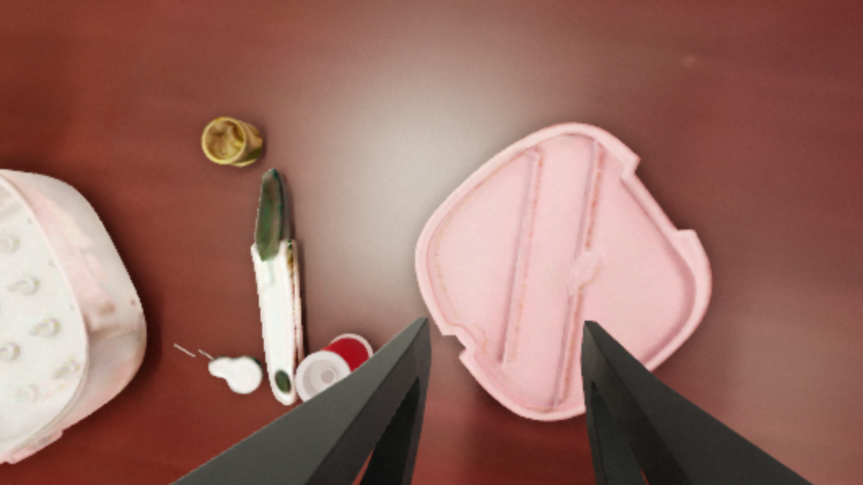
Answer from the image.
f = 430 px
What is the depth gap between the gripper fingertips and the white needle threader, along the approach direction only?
Around 55mm.
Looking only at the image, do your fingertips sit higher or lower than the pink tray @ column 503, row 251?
Lower.
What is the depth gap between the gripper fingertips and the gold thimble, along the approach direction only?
Around 102mm.
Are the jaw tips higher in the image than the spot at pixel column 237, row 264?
No.
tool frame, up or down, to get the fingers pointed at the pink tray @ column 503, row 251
Down.
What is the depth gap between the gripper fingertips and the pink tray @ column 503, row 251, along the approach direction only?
Around 78mm.
